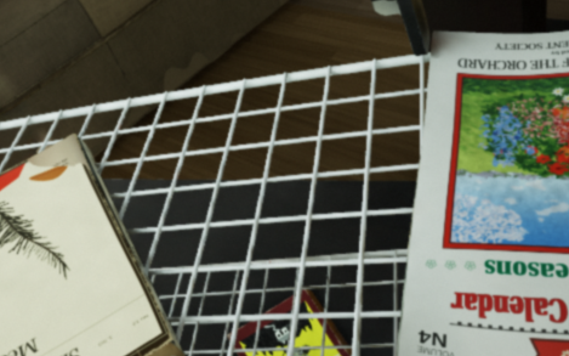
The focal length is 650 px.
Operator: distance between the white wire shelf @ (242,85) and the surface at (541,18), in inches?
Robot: 25.0in.
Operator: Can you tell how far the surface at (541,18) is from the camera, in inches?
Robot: 34.8in.
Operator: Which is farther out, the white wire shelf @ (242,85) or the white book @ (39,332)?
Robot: The white wire shelf.
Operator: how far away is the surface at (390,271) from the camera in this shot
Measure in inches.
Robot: 28.9in.
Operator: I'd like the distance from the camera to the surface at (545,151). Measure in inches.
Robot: 11.4in.
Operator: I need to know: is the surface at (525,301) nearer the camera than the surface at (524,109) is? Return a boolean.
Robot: True
